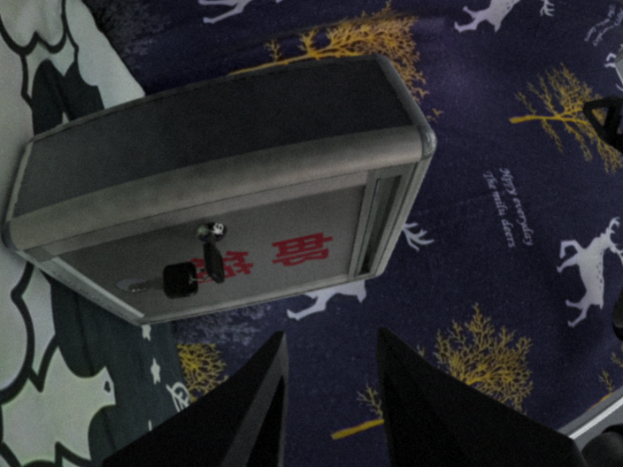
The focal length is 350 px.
Find the depth of the silver metal mailbox at (351, 161). Answer in inches. Roughly is fine.
~7 inches
If I'm looking through this camera, how far away is point (354, 342)? Answer in inches. Roughly is fine.
~19 inches
Find the distance between point (124, 164) and the silver metal mailbox at (351, 161). Answer in inches. Roughly is fine.
~5 inches
Which one's nearer, point (438, 38) or point (17, 155)?
point (17, 155)
how far away is point (354, 342) from the dark grey keys at (173, 272)
Answer in inches. Roughly is fine.
~14 inches
How far is the dark grey keys at (173, 272) from where the picture was taken? Answer in inches. Roughly is fine.
~8 inches
is point (124, 164) behind point (298, 353) depth-wise
no
